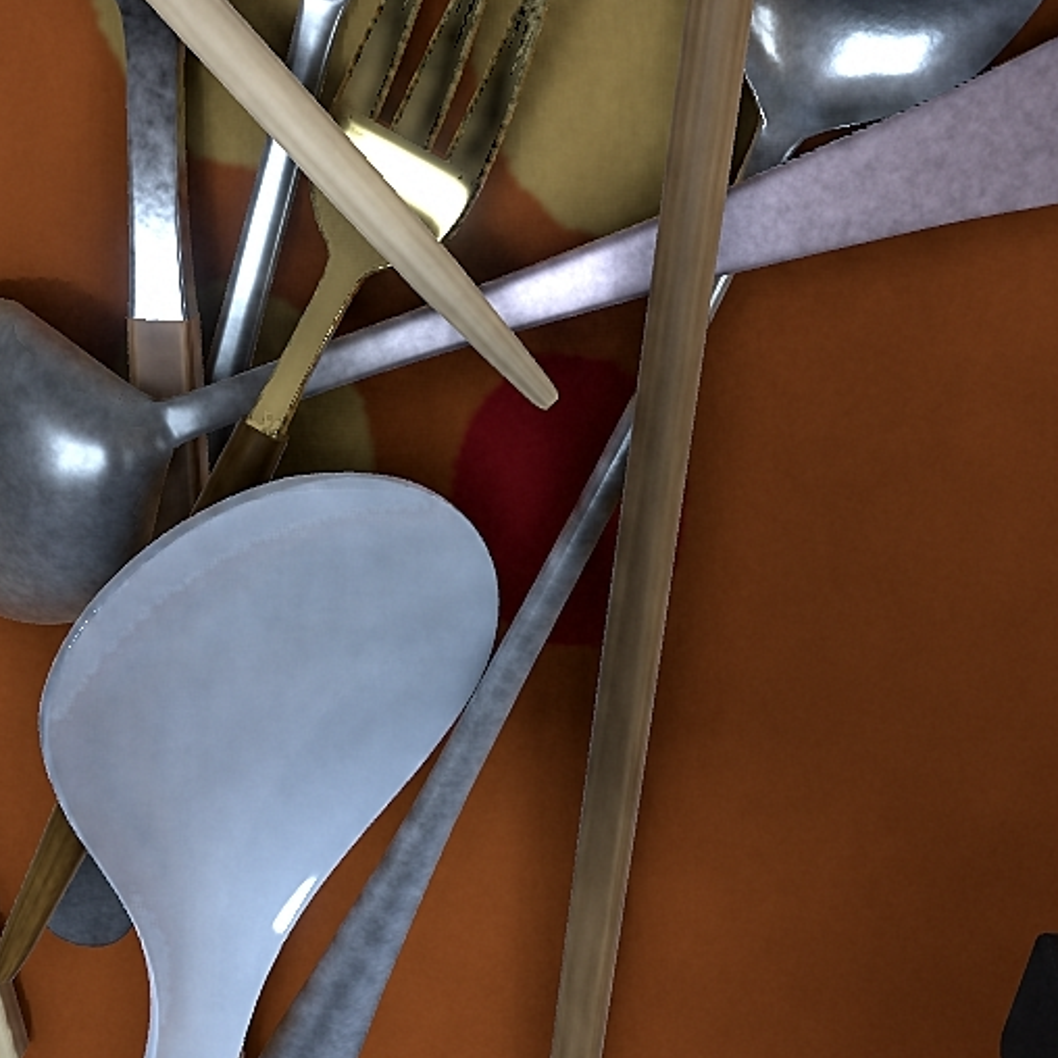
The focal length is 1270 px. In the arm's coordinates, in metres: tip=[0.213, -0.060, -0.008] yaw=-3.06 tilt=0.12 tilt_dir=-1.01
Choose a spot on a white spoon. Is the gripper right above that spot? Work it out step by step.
White spoon: pixel (317, 625)
Spot straight below the gripper: (470, 645)
Gap right in the image ≈ -0.019 m
Gap up in the image ≈ 0.005 m
Image right, in the arm's axes = (cos(yaw), sin(yaw)) = (cos(-3.06), sin(-3.06)) = (-0.997, -0.082)
Image up, in the arm's axes = (-sin(yaw), cos(yaw)) = (0.082, -0.997)
Move = gap right × image right + gap up × image up = -0.019 × (-0.997, -0.082) + 0.005 × (0.082, -0.997) = (0.019, -0.003) m
Goal = tip + move = (0.213, -0.060) + (0.019, -0.003) = (0.232, -0.063) m
Length of the move = √(0.019² + (-0.003)²) = 0.019 m
Lined up (within 0.02 m)? 0.019 < 0.02, so yes
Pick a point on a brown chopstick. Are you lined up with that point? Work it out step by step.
Brown chopstick: pixel (657, 398)
Spot straight below the gripper: (470, 645)
Gap right in the image ≈ 0.018 m
Gap up in the image ≈ 0.038 m
Image right, in the arm's axes = (cos(yaw), sin(yaw)) = (cos(-3.06), sin(-3.06)) = (-0.997, -0.082)
Image up, in the arm's axes = (-sin(yaw), cos(yaw)) = (0.082, -0.997)
Move = gap right × image right + gap up × image up = 0.018 × (-0.997, -0.082) + 0.038 × (0.082, -0.997) = (-0.015, -0.039) m
Goal = tip + move = (0.213, -0.060) + (-0.015, -0.039) = (0.198, -0.099) m
Length of the move = √((-0.015)² + (-0.039)²) = 0.042 m
Lined up (within 0.02 m)? 0.042 ≥ 0.02, so no
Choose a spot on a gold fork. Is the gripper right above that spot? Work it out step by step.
Gold fork: pixel (409, 165)
Spot straight below the gripper: (470, 645)
Gap right in the image ≈ -0.009 m
Gap up in the image ≈ 0.059 m
Image right, in the arm's axes = (cos(yaw), sin(yaw)) = (cos(-3.06), sin(-3.06)) = (-0.997, -0.082)
Image up, in the arm's axes = (-sin(yaw), cos(yaw)) = (0.082, -0.997)
Move = gap right × image right + gap up × image up = -0.009 × (-0.997, -0.082) + 0.059 × (0.082, -0.997) = (0.014, -0.058) m
Goal = tip + move = (0.213, -0.060) + (0.014, -0.058) = (0.227, -0.118) m
Length of the move = √(0.014² + (-0.058)²) = 0.060 m
Lined up (within 0.02 m)? 0.060 ≥ 0.02, so no
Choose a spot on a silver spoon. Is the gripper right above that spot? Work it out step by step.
Silver spoon: pixel (21, 452)
Spot straight below the gripper: (470, 645)
Gap right in the image ≈ -0.051 m
Gap up in the image ≈ 0.026 m
Image right, in the arm's axes = (cos(yaw), sin(yaw)) = (cos(-3.06), sin(-3.06)) = (-0.997, -0.082)
Image up, in the arm's axes = (-sin(yaw), cos(yaw)) = (0.082, -0.997)
Move = gap right × image right + gap up × image up = -0.051 × (-0.997, -0.082) + 0.026 × (0.082, -0.997) = (0.053, -0.022) m
Goal = tip + move = (0.213, -0.060) + (0.053, -0.022) = (0.266, -0.082) m
Length of the move = √(0.053² + (-0.022)²) = 0.057 m
Lined up (within 0.02 m)? 0.057 ≥ 0.02, so no
